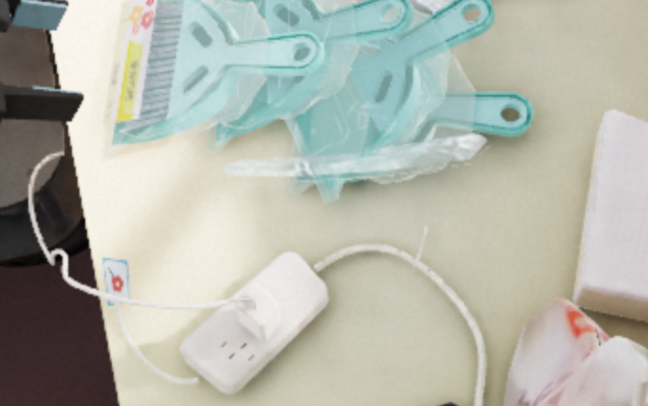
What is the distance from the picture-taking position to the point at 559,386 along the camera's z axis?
117.1cm

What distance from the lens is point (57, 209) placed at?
1.772m

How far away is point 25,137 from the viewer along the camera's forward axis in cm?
169.2

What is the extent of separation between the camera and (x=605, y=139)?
1.256 m

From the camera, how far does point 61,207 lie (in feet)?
5.872

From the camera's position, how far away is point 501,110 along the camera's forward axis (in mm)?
1313

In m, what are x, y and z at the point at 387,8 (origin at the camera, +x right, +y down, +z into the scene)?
(0.052, -0.159, 1.282)

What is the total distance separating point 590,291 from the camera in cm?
122.3

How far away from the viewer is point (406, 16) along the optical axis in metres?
1.264

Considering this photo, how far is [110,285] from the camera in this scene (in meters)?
1.291
